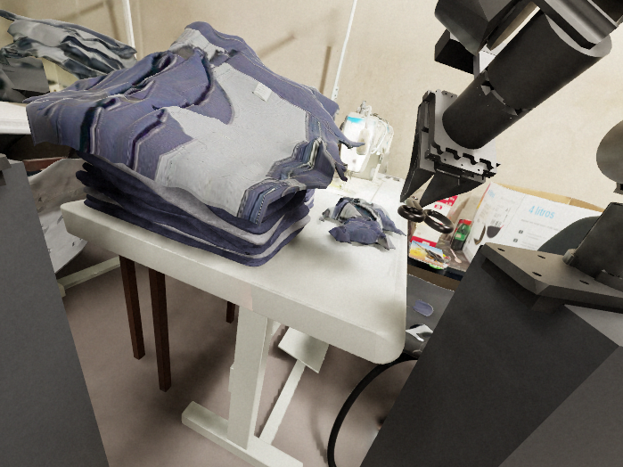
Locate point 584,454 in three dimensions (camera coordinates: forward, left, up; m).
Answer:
(0.213, -0.225, -0.183)

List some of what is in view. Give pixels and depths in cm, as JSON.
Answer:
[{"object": "fabric scrap", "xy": [346, 227], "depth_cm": 45.1}, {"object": "folded garment", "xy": [267, 146], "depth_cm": 36.2}, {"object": "brown wooden furniture", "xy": [159, 337], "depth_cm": 79.0}, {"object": "chair", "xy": [415, 346], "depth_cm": 68.8}]

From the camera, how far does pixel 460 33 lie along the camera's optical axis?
225mm

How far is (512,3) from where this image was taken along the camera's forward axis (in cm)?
19.5

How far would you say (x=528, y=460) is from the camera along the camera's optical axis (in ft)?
0.709

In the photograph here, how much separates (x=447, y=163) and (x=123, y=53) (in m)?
1.529

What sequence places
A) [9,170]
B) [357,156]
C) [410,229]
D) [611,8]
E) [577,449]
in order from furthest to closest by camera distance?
[410,229]
[357,156]
[9,170]
[577,449]
[611,8]

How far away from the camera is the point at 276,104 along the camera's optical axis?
0.457 metres

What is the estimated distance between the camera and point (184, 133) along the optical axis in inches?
12.01

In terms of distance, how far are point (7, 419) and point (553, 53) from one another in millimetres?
606

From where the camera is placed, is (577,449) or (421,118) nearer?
(577,449)

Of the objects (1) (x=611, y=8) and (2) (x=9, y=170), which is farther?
(2) (x=9, y=170)

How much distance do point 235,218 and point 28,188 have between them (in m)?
0.205

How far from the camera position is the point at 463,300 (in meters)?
0.299

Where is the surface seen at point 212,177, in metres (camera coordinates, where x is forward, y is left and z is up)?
(0.266, 0.105, 0.058)

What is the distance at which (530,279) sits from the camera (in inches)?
7.60

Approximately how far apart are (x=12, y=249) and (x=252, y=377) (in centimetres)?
53.5

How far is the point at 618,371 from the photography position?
171 mm
